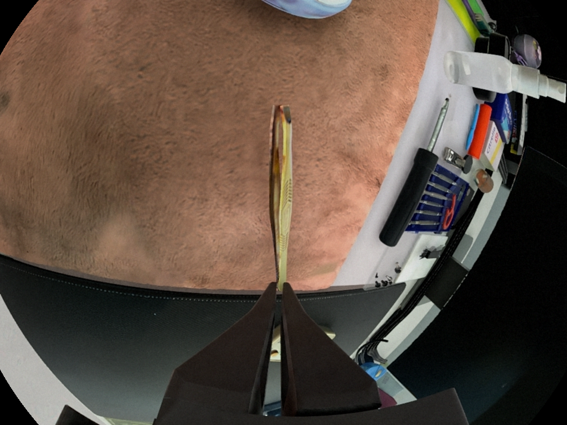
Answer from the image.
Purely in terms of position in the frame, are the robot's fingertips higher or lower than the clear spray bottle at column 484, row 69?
Lower.

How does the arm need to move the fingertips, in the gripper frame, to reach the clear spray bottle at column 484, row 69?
14.6 cm to the right, 14.2 cm up, 4.0 cm forward.

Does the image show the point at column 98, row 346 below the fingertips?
Yes.

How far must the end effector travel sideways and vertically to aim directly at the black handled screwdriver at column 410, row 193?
9.6 cm to the right, 3.6 cm up.

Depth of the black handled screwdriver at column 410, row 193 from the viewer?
15.0 cm.

